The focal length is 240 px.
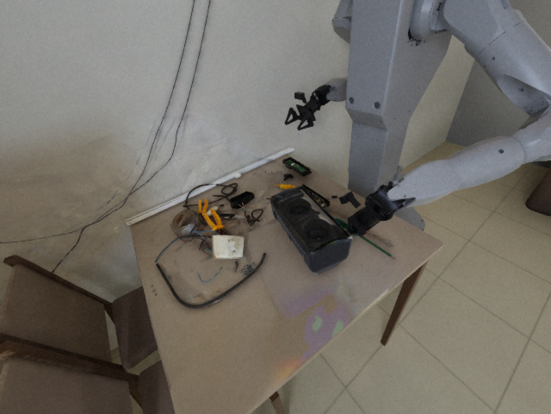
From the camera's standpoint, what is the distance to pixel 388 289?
0.673 metres

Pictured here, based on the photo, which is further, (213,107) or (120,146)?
(213,107)

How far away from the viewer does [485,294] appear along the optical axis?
55.65 inches

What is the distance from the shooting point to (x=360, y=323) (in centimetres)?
135.9

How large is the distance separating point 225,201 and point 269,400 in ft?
3.194

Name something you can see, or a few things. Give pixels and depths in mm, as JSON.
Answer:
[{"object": "black rectangular panel", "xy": [302, 213], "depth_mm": 764}, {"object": "black speaker box", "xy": [340, 249], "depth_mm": 680}, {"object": "yellow pliers", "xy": [219, 226], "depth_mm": 907}, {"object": "white cable trunking strip", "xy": [169, 204], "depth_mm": 1087}, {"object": "black plastic casing", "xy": [249, 196], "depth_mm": 1046}]

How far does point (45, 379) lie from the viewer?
0.589 m

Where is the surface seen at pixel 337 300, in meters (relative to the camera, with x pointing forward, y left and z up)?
(0.663, -0.175, -0.262)

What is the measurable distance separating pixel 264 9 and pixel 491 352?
193.5cm

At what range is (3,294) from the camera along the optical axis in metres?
0.949

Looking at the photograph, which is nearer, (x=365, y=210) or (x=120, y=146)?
(x=365, y=210)

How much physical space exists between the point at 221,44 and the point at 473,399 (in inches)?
74.07

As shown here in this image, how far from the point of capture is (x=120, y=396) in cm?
74.9

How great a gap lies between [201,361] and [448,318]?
4.598 ft

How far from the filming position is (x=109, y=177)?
924 millimetres

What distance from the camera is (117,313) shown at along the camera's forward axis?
1.045 metres

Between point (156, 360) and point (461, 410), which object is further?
point (156, 360)

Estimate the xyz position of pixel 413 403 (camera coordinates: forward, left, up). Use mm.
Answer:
(1070, -626, -888)
